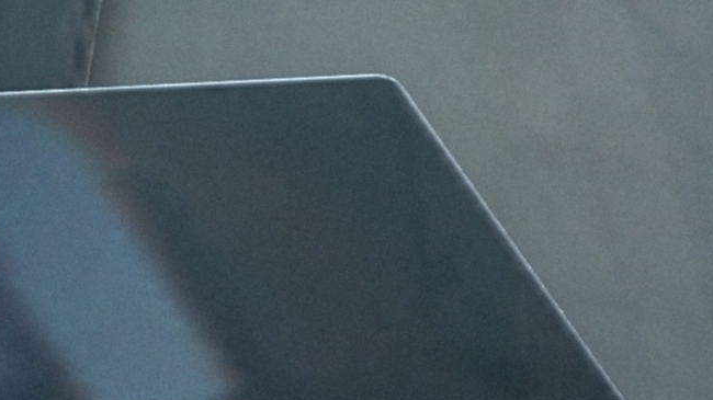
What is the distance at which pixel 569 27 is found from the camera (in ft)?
2.071

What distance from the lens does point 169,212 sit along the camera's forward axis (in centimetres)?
52.2

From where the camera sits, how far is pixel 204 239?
51.7 centimetres

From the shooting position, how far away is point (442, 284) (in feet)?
1.670

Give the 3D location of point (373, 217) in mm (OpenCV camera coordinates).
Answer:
(2, 2, 522)

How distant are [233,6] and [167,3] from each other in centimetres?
1.1

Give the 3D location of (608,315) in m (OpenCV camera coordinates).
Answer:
(0.037, 0.017, 0.564)

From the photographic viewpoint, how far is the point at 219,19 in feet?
2.072

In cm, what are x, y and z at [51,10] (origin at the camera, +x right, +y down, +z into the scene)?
(-4.9, -3.0, 61.0)

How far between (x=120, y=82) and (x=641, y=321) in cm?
10.2

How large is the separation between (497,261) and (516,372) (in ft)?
0.082

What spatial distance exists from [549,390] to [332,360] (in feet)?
0.093

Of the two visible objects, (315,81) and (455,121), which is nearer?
(315,81)

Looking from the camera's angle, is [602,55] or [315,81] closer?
[315,81]

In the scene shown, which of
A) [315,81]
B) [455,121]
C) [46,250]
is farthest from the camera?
[455,121]

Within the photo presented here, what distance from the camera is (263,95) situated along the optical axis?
0.547 m

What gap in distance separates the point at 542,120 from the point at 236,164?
0.293 feet

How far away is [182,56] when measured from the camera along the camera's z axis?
2.040 feet

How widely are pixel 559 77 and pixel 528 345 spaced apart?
0.127 m

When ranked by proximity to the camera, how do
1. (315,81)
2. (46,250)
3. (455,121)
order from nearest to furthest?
(46,250)
(315,81)
(455,121)

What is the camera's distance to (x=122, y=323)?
500 mm

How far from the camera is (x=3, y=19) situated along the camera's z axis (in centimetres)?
60.7

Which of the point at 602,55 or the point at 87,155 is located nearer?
the point at 87,155
